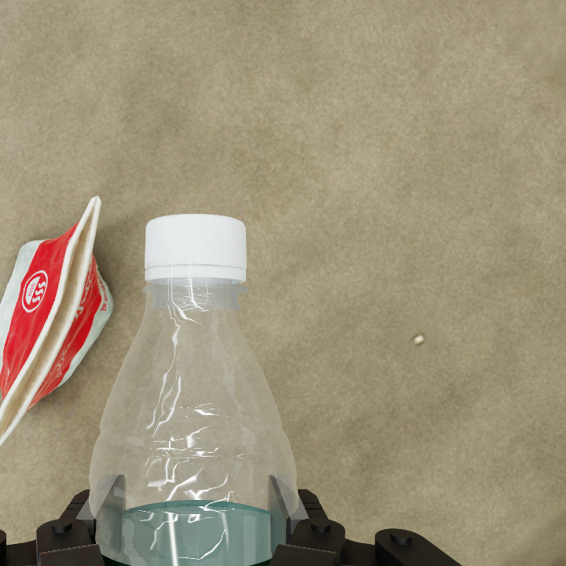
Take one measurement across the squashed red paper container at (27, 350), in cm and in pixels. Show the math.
Actual size ~ 15.9 cm
Edge pixels: (10, 434), (96, 195)
Size in pixels = sqrt((96 - 10)**2 + (434 - 195)**2) = 254 px
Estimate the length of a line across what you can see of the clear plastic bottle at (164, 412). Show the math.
Actual size ~ 4.8 cm
Edge pixels: (103, 412), (278, 412)
Size in pixels = 278 - 103 = 175 px
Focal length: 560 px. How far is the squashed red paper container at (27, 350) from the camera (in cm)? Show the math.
Depth = focal length * actual size / size in pixels = 560 * 15.9 / 254 = 35.1 cm
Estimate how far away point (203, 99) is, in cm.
44.9
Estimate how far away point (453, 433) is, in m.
0.46
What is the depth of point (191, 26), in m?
0.45
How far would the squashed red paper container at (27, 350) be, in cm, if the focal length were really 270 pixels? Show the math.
Depth = focal length * actual size / size in pixels = 270 * 15.9 / 254 = 16.9 cm
